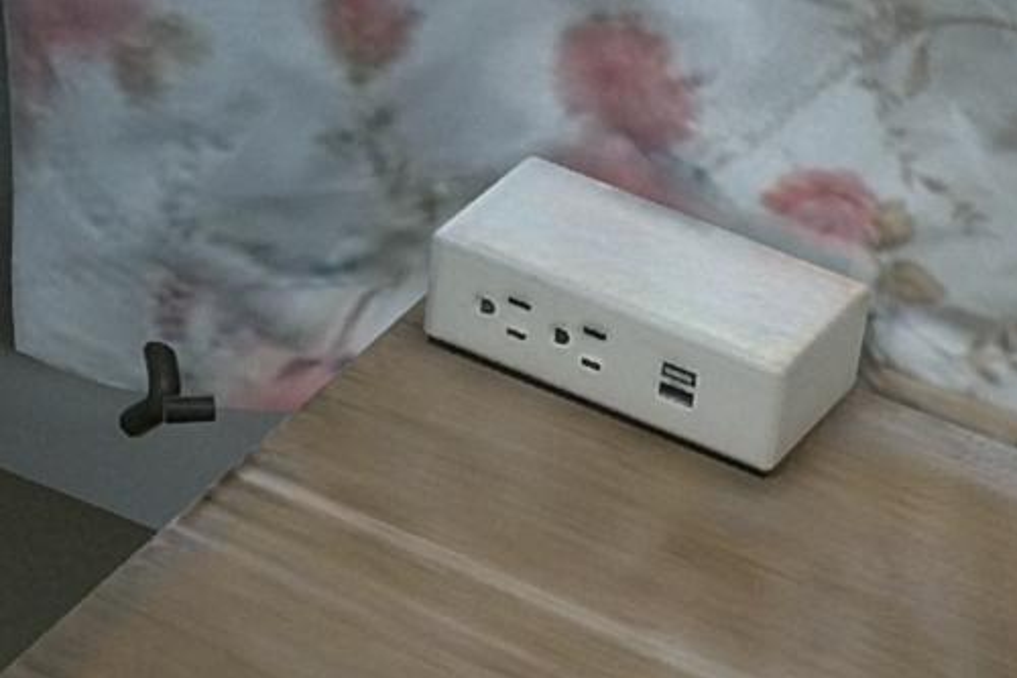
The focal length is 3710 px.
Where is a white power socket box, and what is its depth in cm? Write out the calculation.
Location: (568, 259)
Endpoints: (437, 231), (843, 393)
Span in pixels = √((843 - 437)² + (393 - 231)²) = 437 px
Physical span ≈ 15.4 cm
Distance = focal length × physical span / span in pixels = 3710 × 15.4 / 437 = 130.7 cm
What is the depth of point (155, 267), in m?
1.349
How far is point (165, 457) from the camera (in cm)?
257.0
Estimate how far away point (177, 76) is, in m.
1.306
